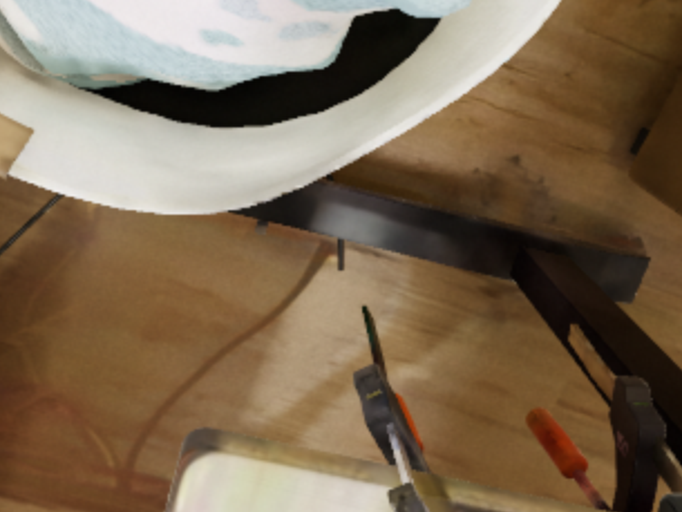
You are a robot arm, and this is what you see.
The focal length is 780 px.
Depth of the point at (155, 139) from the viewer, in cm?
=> 43.1
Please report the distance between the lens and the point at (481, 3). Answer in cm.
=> 42.2
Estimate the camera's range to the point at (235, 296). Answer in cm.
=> 127.0
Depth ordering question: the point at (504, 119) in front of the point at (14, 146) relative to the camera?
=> no
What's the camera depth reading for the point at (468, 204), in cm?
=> 124.4
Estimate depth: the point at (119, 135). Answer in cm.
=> 42.3
